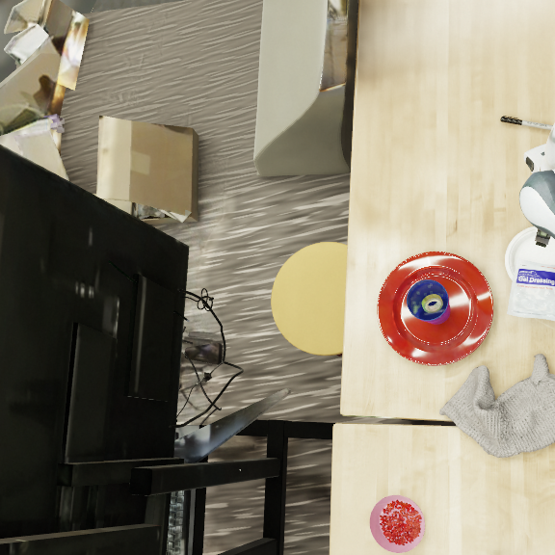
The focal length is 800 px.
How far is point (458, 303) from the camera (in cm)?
179.6
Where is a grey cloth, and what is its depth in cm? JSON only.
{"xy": [540, 395], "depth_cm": 168.5}
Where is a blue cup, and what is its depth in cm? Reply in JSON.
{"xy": [412, 295], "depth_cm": 171.4}
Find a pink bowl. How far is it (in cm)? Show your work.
Position in the image: (377, 512)
Opposite edges: (370, 524), (424, 524)
Apparent size = 424 − 370 = 54 px
Physical size ≈ 11.8 cm
Distance from the camera = focal length × physical size / apparent size = 800 × 11.8 / 54 = 174.8 cm
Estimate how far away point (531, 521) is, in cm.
166.9
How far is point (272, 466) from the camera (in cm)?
261.2
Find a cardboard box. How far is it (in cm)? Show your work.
Position in the image: (134, 161)
Opposite edges: (97, 169), (198, 172)
Apparent size = √((198 − 97)² + (172 − 169)²) = 101 px
Physical size ≈ 38.0 cm
Distance from the camera = focal length × physical size / apparent size = 800 × 38.0 / 101 = 301.0 cm
